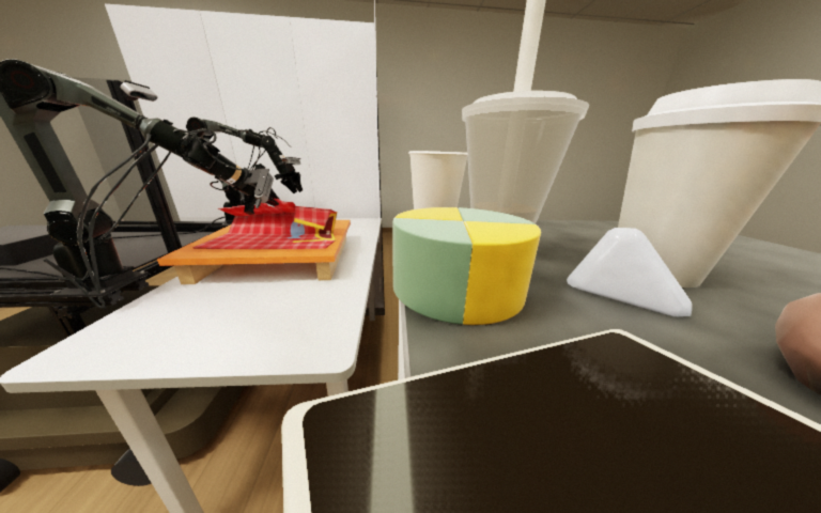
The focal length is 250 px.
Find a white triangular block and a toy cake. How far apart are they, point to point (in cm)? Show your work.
White triangular block: at (639, 277), depth ≈ 14.6 cm
Toy cake: at (428, 282), depth ≈ 12.5 cm
Gap in the image plane ≈ 12.5 cm
Depth gap = 14.6 - 12.5 = 2.1 cm
Total distance = √(gap in the image plane² + depth gap²) = √(12.5² + 2.1²) = 12.7 cm
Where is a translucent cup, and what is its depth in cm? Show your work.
Pixel: (530, 142)
Edge pixels: (488, 95), (574, 134)
Size in the image = √((574 - 488)² + (134 - 95)²) = 94 px
Real size ≈ 6.5 cm
Distance from the camera = focal length · real size / size in the image = 250 · 6.5 / 94 = 17.3 cm
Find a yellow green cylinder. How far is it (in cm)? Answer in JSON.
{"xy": [507, 270], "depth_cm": 11.8}
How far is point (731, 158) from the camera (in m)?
0.136
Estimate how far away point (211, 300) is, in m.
0.673
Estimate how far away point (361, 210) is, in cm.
157.7
